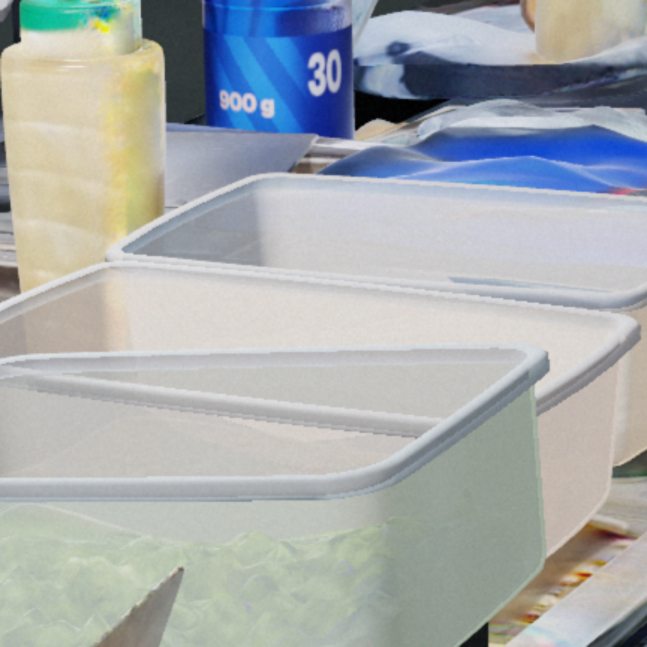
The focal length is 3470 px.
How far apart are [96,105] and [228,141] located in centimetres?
48.6

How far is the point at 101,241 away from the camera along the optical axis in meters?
1.852

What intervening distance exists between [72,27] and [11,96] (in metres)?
0.052

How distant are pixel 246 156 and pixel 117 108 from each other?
43.7cm

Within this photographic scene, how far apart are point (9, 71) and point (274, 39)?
0.560 meters

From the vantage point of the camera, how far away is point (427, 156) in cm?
221.2

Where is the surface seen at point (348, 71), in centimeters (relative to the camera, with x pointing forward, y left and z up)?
(242.4, -1.7, 17.6)

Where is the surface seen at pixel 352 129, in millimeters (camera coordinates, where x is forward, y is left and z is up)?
(2443, -21, 137)

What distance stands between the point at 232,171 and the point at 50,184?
1.287 ft

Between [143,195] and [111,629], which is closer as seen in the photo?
[111,629]

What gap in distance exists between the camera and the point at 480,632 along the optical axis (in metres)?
1.456

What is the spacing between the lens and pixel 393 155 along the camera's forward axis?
7.122 ft

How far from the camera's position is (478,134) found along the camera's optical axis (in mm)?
2247

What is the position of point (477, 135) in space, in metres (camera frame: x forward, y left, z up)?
(2.246, -0.099, 0.122)

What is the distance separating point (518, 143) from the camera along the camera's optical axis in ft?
7.315

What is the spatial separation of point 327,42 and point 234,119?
84mm

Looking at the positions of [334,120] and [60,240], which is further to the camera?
[334,120]

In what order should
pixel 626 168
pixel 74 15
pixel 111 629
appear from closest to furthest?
pixel 111 629 < pixel 74 15 < pixel 626 168

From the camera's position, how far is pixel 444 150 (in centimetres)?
223.6

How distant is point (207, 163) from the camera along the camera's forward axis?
2.248m

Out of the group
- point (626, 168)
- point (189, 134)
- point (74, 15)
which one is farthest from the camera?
point (189, 134)

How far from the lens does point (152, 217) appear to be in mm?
1868
